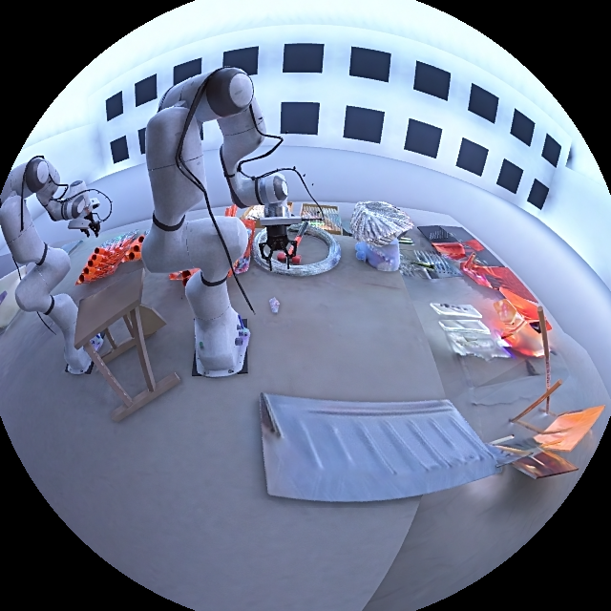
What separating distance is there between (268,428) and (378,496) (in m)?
0.307

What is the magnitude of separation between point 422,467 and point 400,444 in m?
0.089

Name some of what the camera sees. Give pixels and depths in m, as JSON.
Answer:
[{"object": "small wooden stool", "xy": [130, 307], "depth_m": 0.430}, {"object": "pale blue-grey ribbed slab", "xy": [403, 460], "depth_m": 0.408}]

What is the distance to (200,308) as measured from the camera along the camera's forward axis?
0.516m

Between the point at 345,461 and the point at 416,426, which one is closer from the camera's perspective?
the point at 345,461

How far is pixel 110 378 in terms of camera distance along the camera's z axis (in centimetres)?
40.4

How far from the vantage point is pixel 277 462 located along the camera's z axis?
0.408 m

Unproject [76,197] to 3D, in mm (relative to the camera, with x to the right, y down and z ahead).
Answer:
(-952, -451, 496)

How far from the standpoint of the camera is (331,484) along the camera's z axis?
376 mm

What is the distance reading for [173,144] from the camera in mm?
249

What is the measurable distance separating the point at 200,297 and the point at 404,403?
584mm

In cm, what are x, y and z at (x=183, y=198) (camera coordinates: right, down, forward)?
(-21.5, -19.0, 32.4)

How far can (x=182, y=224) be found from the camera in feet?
1.304

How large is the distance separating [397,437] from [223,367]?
496 millimetres

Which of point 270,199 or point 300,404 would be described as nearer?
point 300,404

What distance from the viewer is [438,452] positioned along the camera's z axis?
0.413m

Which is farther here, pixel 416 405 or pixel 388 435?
pixel 416 405

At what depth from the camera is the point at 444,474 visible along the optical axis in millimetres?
366
